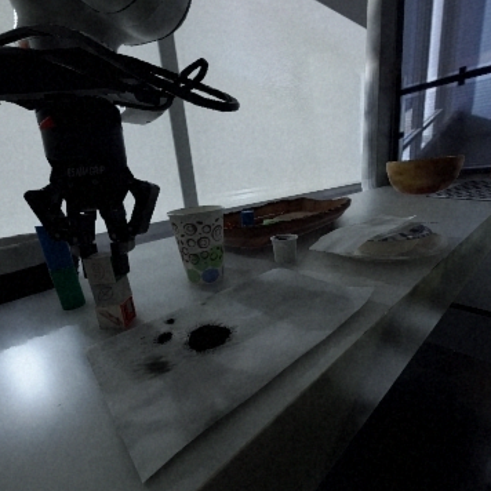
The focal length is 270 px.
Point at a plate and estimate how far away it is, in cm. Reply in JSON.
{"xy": [425, 243], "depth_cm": 50.2}
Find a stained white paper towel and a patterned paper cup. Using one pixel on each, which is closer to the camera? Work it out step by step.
Stained white paper towel: pixel (276, 322), depth ≈ 29.4 cm
Patterned paper cup: pixel (203, 222), depth ≈ 38.0 cm
Compare the depths: 29.4 < 38.0
Closer to the camera: stained white paper towel
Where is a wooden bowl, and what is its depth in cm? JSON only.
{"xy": [444, 175], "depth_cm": 108.9}
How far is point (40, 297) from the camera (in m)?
0.43
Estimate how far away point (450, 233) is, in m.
0.56
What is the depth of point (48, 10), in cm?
23.1
